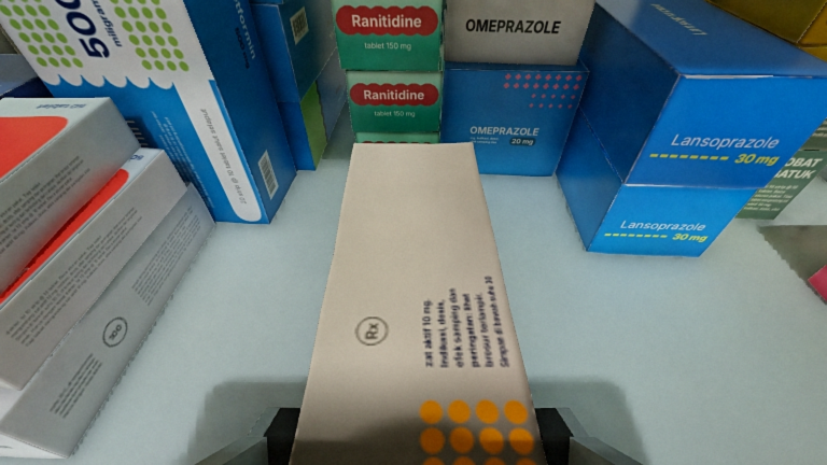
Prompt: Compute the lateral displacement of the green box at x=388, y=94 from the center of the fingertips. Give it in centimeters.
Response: left by 1.9 cm

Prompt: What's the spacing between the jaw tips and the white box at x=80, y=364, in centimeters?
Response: 15.5 cm

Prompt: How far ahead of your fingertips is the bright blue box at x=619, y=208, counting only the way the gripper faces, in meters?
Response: 0.094 m

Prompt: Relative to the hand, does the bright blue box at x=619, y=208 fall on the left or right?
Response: right

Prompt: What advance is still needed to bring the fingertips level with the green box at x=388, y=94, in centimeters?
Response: 13.8 cm

